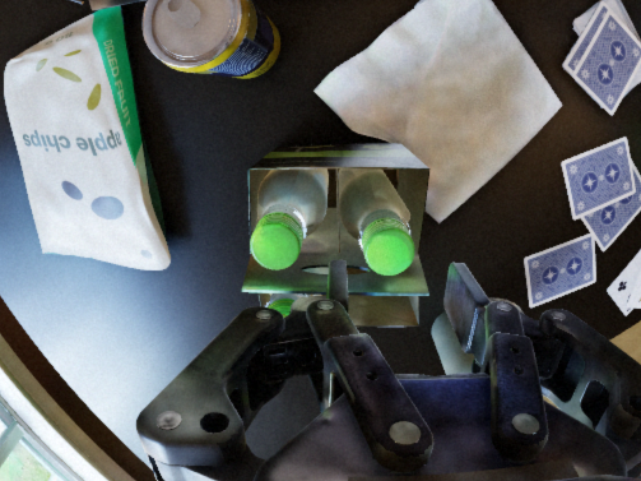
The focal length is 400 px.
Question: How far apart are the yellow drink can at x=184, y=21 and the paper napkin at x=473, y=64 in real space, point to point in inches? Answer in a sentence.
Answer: The paper napkin at x=473, y=64 lies at a distance from the yellow drink can at x=184, y=21 of about 9.4 inches.

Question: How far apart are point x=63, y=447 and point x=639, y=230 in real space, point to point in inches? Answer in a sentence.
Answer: Point x=639, y=230 lies at a distance from point x=63, y=447 of about 51.8 inches.

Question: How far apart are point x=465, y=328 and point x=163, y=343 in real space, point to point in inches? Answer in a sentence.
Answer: Point x=163, y=343 lies at a distance from point x=465, y=328 of about 14.7 inches.

